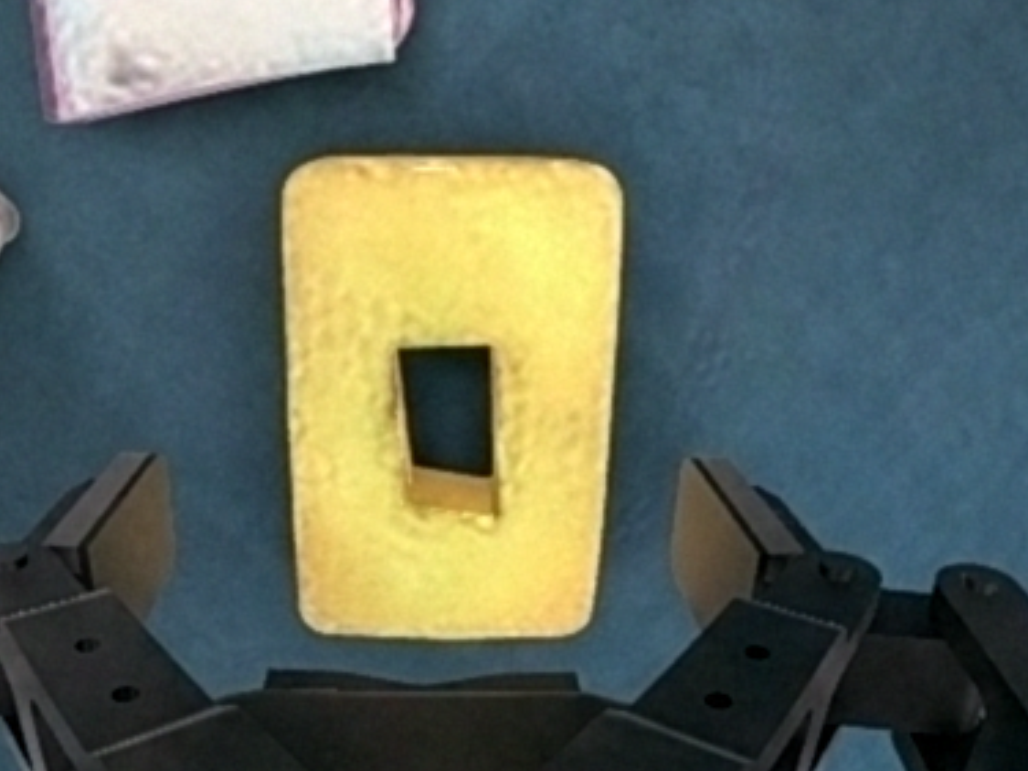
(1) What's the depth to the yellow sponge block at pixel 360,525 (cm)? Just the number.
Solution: 19.8
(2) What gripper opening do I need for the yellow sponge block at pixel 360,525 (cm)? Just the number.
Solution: 6.9
